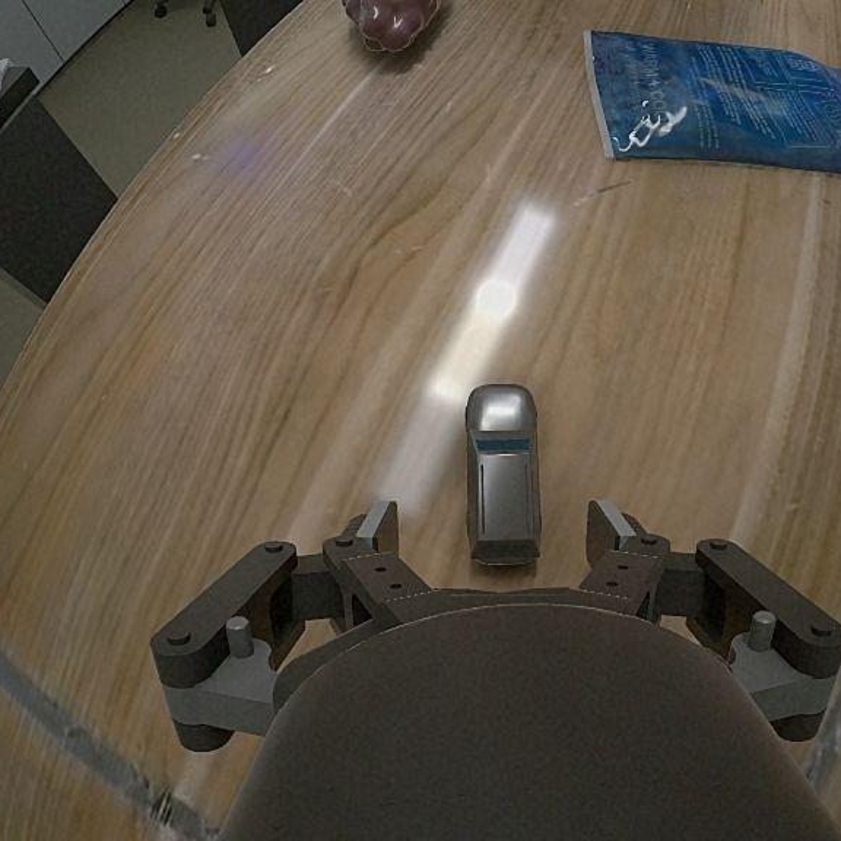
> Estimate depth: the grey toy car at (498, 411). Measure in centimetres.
Measured from the camera, the grey toy car at (498, 411) is 22.7 centimetres away.
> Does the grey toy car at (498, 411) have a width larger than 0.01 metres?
yes
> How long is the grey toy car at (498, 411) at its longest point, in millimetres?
The maximum extent of the grey toy car at (498, 411) is roughly 73 millimetres.
